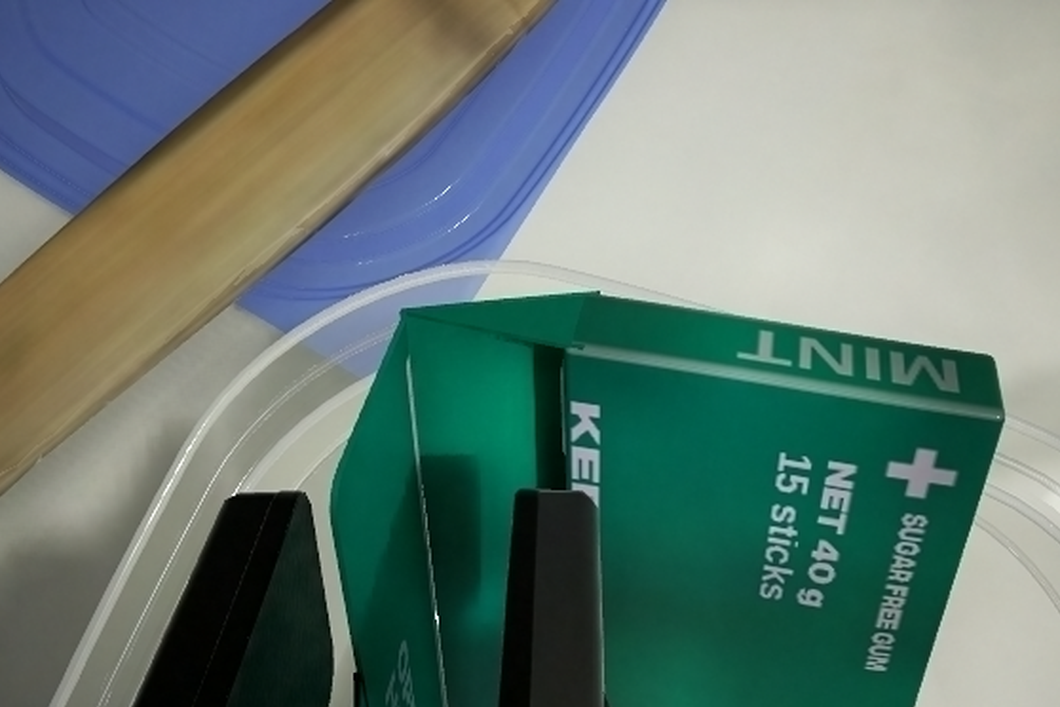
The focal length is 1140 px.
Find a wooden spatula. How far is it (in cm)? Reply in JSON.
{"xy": [219, 232], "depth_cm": 17.3}
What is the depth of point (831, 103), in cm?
19.5
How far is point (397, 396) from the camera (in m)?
0.107
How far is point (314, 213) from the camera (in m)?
0.174
